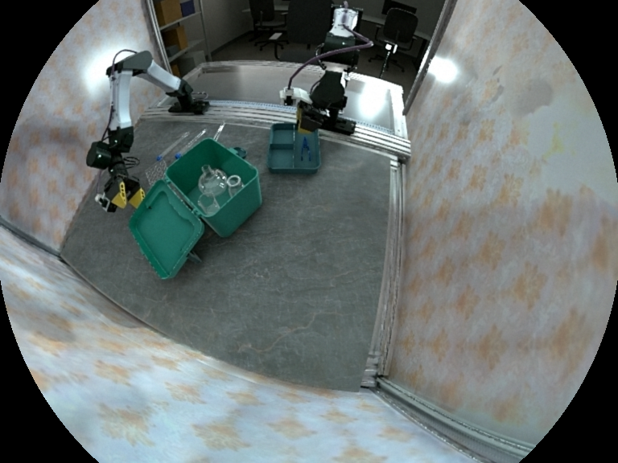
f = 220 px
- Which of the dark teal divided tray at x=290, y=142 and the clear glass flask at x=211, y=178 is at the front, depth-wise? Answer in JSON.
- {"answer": "clear glass flask"}
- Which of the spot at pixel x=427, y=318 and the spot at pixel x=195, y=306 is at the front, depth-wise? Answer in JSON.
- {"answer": "spot at pixel x=427, y=318"}
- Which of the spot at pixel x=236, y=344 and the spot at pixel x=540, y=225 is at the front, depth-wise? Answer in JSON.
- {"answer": "spot at pixel x=540, y=225"}
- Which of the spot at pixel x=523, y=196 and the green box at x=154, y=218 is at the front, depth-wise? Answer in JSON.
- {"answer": "spot at pixel x=523, y=196"}
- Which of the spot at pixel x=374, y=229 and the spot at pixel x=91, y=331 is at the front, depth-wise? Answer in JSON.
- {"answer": "spot at pixel x=91, y=331"}
